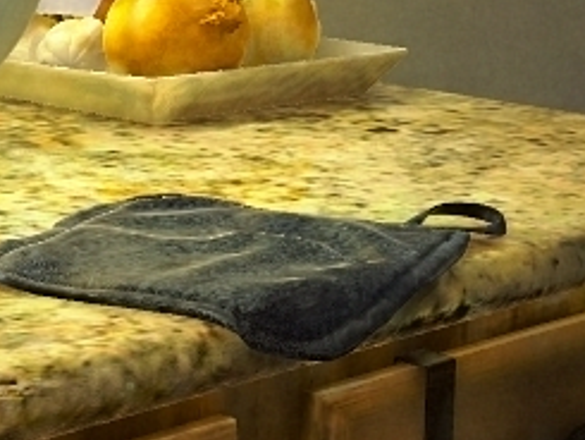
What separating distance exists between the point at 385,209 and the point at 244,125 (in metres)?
0.27

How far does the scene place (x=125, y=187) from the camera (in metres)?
1.21

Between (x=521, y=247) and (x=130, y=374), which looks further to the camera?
(x=521, y=247)

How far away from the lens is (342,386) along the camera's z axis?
1.03 metres

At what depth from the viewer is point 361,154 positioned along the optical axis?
4.400 ft

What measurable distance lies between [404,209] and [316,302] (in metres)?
0.23

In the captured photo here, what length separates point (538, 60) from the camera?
226.3 centimetres

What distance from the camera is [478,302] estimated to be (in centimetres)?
105.8

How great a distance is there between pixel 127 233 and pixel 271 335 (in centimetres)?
13.9

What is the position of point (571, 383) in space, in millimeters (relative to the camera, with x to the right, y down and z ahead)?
(150, 88, 1167)

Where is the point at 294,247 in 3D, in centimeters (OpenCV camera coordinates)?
(0.1, 1.3, 103.5)

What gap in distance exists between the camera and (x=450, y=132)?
143.3 centimetres

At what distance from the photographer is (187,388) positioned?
0.90 m

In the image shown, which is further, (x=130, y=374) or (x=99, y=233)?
(x=99, y=233)

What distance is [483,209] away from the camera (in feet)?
3.71

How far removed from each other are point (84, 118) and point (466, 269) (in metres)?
0.45

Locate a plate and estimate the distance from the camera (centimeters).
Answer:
[259,84], 147.2 centimeters

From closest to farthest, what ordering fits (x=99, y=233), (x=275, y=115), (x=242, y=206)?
(x=99, y=233)
(x=242, y=206)
(x=275, y=115)
